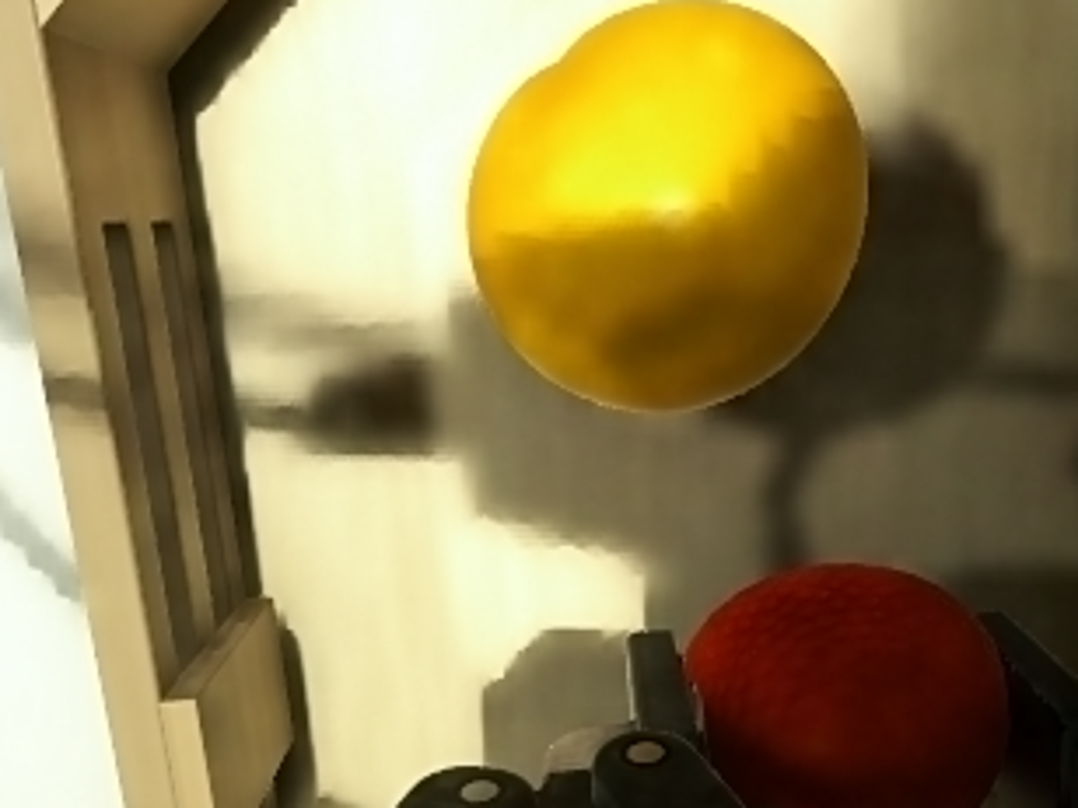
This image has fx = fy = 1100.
the yellow round fruit near x=736, y=134 z distance from camera (cm): 14.2
the yellow round fruit near x=736, y=134 width (real) (cm): 5.8
